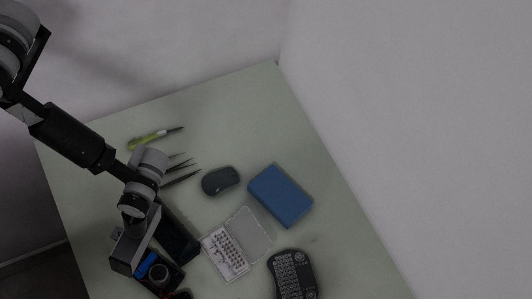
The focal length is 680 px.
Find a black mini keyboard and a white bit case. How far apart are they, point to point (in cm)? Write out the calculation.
Black mini keyboard: at (296, 294), depth ~ 152.2 cm
White bit case: at (247, 230), depth ~ 157.5 cm
Gap in the image plane ~ 17.5 cm
Depth gap = 157.5 - 152.2 = 5.3 cm
Total distance = sqrt(gap in the image plane**2 + depth gap**2) = sqrt(17.5**2 + 5.3**2) = 18.3 cm
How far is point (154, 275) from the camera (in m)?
1.50
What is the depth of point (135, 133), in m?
1.73
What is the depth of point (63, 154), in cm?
111.4
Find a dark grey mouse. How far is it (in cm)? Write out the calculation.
Pixel: (221, 184)
Edge pixels: (202, 189), (237, 172)
Span in the image = sqrt((237 - 202)**2 + (189 - 172)**2) = 39 px
True span ~ 9.4 cm
Depth = focal length * true span / span in the image = 680 * 9.4 / 39 = 163.9 cm
